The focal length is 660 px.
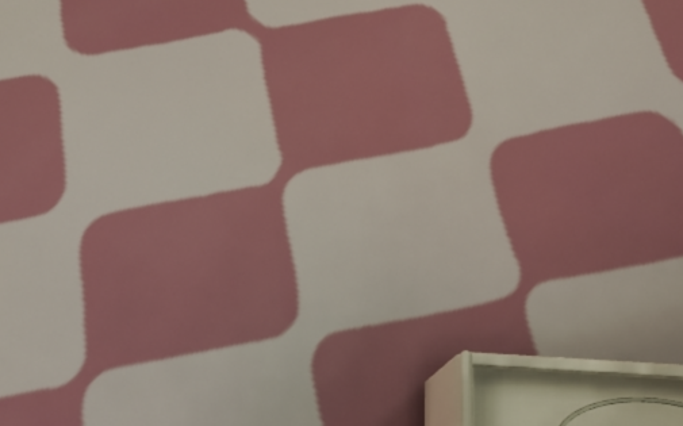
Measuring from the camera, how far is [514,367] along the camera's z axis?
0.602 ft

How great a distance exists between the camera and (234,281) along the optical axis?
0.266 meters

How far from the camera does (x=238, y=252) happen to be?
0.271 m

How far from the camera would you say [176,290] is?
0.265 metres

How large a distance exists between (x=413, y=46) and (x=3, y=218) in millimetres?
195

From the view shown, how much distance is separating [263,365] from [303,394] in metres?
0.019

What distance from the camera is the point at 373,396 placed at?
25.1 centimetres

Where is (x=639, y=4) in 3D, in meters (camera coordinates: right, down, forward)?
(0.137, -0.095, 0.315)

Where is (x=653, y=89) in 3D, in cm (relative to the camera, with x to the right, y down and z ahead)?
(13.7, -5.4, 30.0)

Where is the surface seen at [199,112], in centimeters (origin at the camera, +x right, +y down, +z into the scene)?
(-6.3, -4.4, 29.4)

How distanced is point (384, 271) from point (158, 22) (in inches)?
6.24

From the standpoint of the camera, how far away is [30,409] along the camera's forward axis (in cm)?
24.7

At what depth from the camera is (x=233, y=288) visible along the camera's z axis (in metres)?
0.265

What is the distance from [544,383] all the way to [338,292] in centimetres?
9.9

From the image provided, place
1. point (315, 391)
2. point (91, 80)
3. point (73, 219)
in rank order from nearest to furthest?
point (315, 391), point (73, 219), point (91, 80)

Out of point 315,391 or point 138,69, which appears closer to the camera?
point 315,391

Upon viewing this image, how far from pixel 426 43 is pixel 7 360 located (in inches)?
8.83

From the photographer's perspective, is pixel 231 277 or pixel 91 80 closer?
pixel 231 277

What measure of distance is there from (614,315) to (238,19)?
20.9cm

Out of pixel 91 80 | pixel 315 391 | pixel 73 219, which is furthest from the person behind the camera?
pixel 91 80

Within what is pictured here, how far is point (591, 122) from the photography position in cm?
29.4

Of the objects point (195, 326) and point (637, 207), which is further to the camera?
point (637, 207)

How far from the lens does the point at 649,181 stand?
284 millimetres
